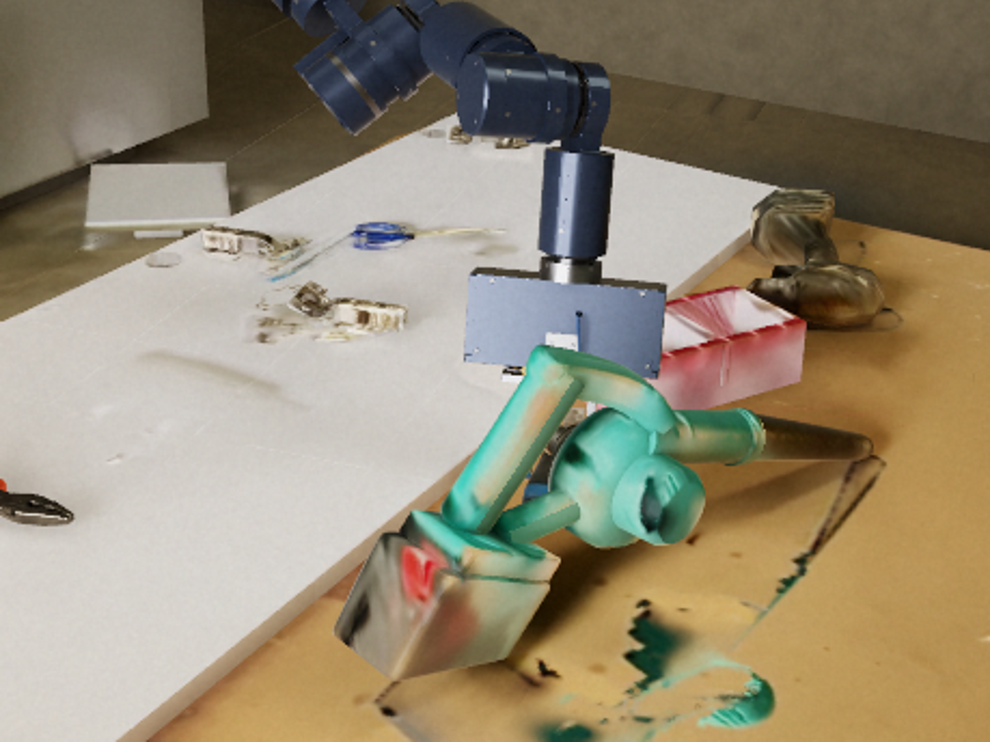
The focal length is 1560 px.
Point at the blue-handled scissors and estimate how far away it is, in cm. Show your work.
Position in the image: (395, 229)
Endpoints: (353, 235), (469, 235)
Span in pixels = 469 − 353 = 116 px
True span ≈ 12.9 cm
Distance = focal length × true span ÷ span in pixels = 1560 × 12.9 ÷ 116 = 173.5 cm
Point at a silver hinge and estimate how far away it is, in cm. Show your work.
Position in the image: (365, 313)
Endpoints: (293, 296), (402, 326)
Span in pixels = √((402 − 293)² + (326 − 296)²) = 113 px
True span ≈ 11.2 cm
Distance = focal length × true span ÷ span in pixels = 1560 × 11.2 ÷ 113 = 154.6 cm
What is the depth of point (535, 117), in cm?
121.1
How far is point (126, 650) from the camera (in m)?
1.07
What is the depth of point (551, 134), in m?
1.23
